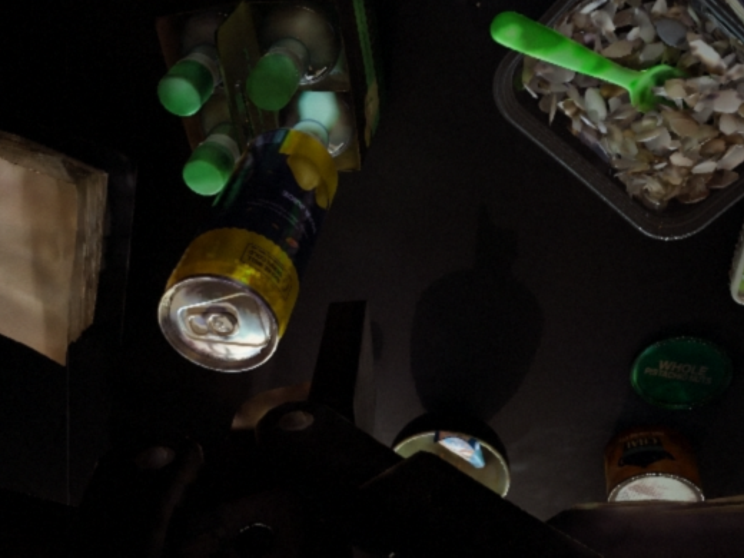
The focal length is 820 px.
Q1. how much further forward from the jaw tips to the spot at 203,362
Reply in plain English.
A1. The approach depth from the fingertips to the spot at 203,362 is about 6.9 inches.

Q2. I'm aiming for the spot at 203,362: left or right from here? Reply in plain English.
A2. The side of the gripper that the spot at 203,362 is on is the left.

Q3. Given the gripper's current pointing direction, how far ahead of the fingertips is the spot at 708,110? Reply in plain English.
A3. Projected onto the approach axis, the distance from the fingertips to the spot at 708,110 comes to 15.3 inches.

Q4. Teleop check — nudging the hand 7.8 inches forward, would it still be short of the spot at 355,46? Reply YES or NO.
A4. YES

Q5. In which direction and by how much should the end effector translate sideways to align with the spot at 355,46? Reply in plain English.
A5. The horizontal offset in the image from the tool tip to the spot at 355,46 is 2.8 inches left.

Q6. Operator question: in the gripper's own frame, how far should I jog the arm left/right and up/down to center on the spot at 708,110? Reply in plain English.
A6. To center the spot at 708,110 on the tool axis, the gripper moves 6.4 inches right and 1.9 inches down.

